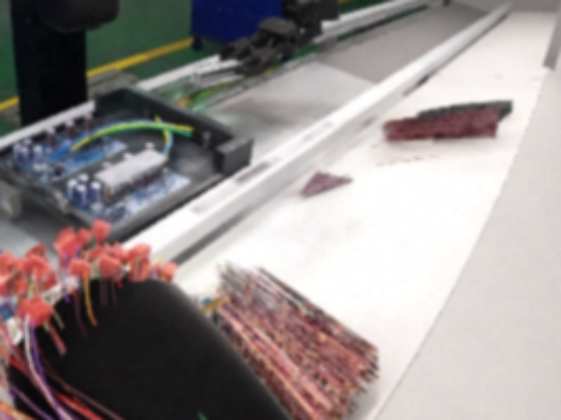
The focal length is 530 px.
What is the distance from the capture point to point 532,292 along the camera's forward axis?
643 millimetres

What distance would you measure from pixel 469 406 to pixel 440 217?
302 millimetres

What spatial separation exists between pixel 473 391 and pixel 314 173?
0.518m

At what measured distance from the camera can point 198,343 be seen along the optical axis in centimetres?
39.9

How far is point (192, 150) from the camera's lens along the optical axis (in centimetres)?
84.3

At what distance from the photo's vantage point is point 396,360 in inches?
18.58

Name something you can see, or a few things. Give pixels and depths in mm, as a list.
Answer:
- dark grey tray (232,154): 779 mm
- blue circuit board (78,156): 770 mm

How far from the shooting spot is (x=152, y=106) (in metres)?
0.880

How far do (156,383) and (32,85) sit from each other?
114.2 cm

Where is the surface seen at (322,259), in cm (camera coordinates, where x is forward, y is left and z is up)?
(65.5, -5.3, -6.0)

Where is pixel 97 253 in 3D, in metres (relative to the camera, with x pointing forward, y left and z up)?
(0.458, 0.165, -0.039)

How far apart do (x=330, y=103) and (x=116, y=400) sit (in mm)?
1131

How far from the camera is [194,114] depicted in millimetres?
847

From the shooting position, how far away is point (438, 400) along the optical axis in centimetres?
45.5

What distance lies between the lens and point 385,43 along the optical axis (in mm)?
1953
